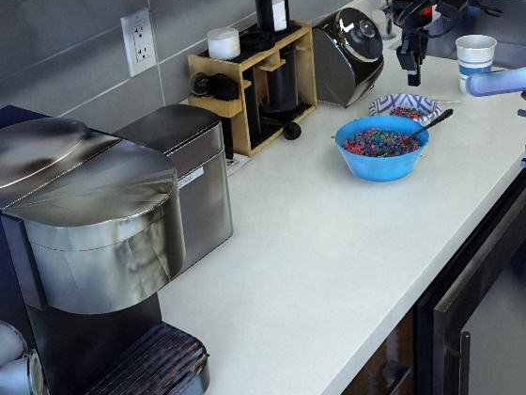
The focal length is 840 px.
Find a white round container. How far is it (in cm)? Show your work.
Pixel: (224, 41)
Endpoints: (222, 28), (225, 60)
Apparent size = sqrt((225 - 222)^2 + (60 - 28)^2) = 32 px
Real size: about 6.5 cm
Distance from the camera = focal length * real size / apparent size = 840 * 6.5 / 32 = 170.6 cm
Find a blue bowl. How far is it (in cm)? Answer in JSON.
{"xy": [358, 166], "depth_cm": 153.9}
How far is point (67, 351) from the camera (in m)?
1.036
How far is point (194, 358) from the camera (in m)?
1.107
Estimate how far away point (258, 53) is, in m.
1.646
